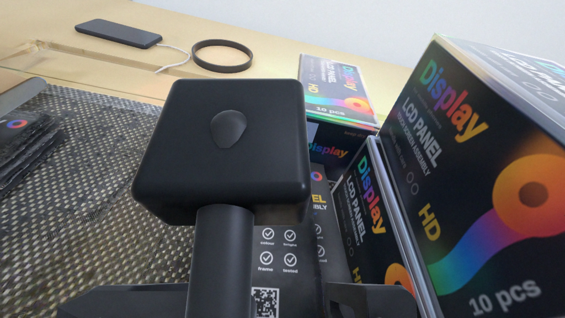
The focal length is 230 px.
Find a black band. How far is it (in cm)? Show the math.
Position in the image: (215, 69)
Opposite edges: (192, 56), (253, 56)
Apparent size = 253 - 192 = 61 px
Real size ≈ 13.6 cm
Depth = focal length · real size / apparent size = 230 · 13.6 / 61 = 51.3 cm
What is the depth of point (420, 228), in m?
0.151
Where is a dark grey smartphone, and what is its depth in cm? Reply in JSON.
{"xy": [114, 32], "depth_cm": 49.1}
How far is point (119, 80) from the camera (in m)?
0.401
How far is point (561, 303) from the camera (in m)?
0.077
